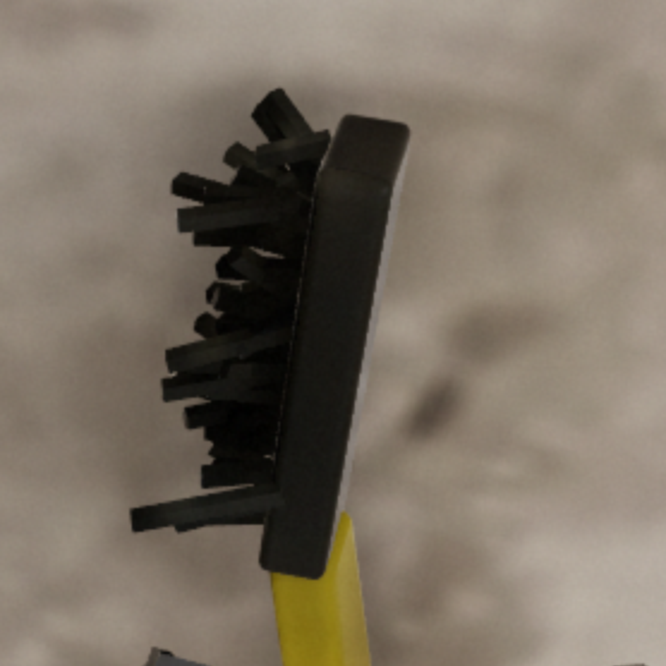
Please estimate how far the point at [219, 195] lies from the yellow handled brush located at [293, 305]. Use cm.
0.9 cm
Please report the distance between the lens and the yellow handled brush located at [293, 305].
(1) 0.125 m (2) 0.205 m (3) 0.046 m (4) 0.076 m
1
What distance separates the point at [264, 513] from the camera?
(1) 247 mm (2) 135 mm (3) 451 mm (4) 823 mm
2
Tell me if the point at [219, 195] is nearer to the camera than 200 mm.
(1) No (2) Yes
2
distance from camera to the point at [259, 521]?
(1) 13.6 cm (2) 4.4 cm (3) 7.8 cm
1
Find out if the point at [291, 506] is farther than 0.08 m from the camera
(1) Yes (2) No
1
